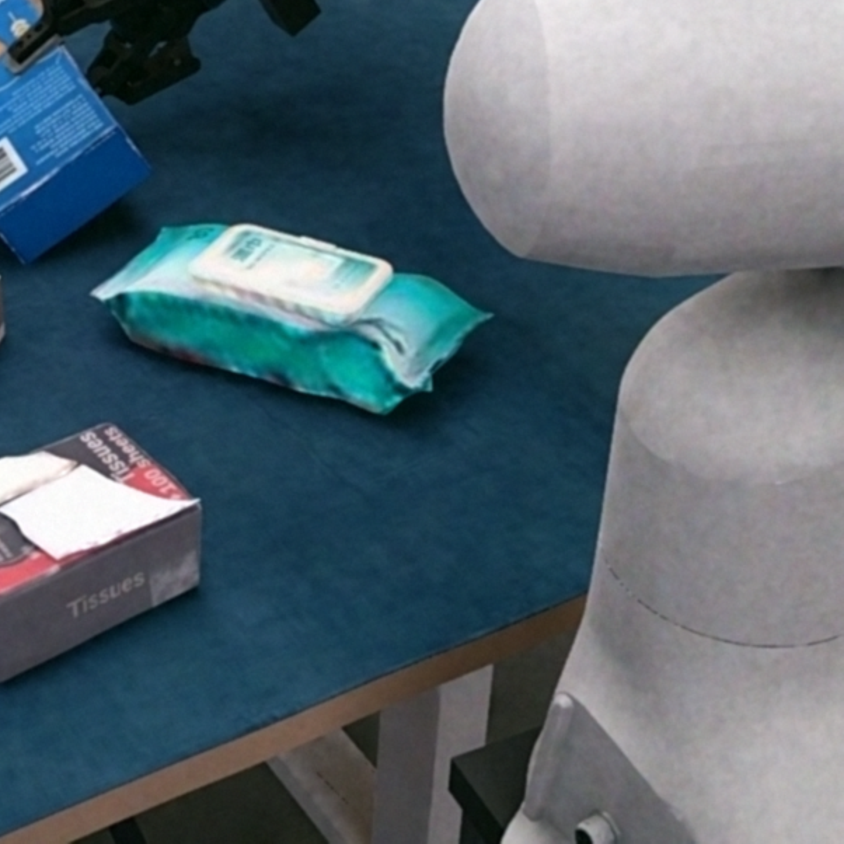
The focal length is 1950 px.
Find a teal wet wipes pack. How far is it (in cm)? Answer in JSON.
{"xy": [373, 354], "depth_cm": 105.8}
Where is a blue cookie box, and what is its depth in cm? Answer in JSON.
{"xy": [56, 161], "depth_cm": 116.7}
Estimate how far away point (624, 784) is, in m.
0.747
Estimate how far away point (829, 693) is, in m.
0.721
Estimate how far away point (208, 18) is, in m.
1.494
